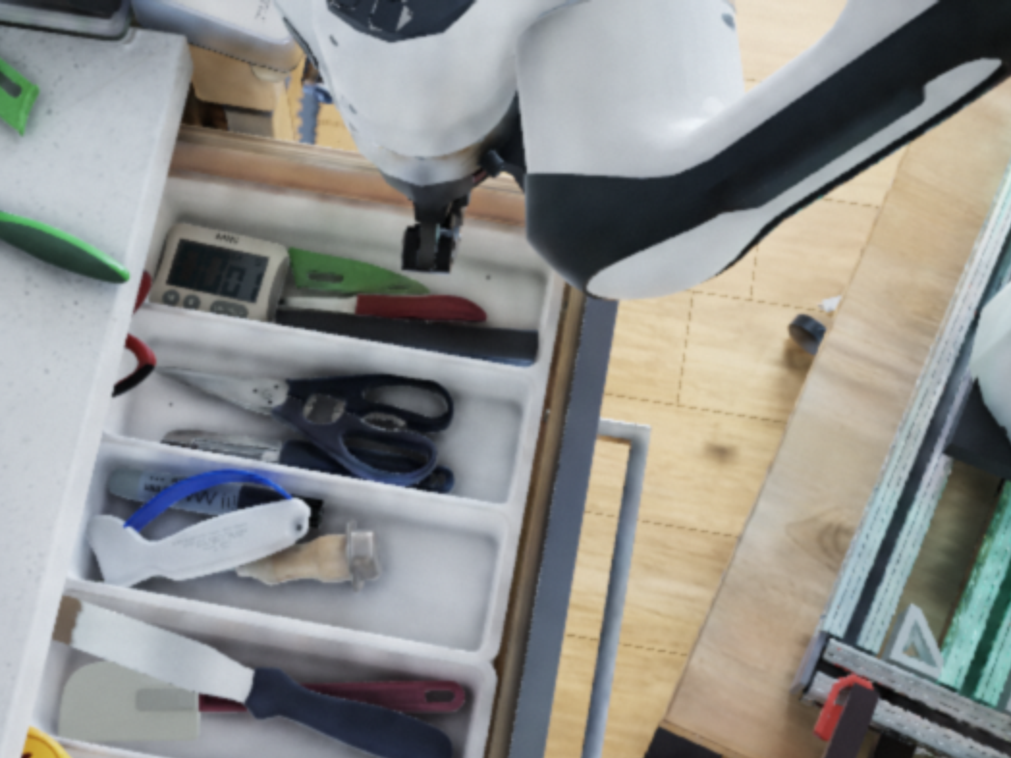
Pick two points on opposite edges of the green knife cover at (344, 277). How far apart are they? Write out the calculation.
Physical size ≈ 9.4 cm
Edge pixels: (291, 267), (428, 294)
Apparent size = √((428 − 291)² + (294 − 267)²) = 140 px
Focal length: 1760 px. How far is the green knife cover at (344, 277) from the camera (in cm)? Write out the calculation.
Depth = focal length × physical size / apparent size = 1760 × 9.4 / 140 = 118.2 cm
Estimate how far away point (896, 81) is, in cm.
60.9
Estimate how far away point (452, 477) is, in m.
1.128
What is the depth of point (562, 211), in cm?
71.8
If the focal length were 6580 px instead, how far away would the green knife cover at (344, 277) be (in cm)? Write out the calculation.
Depth = focal length × physical size / apparent size = 6580 × 9.4 / 140 = 441.8 cm
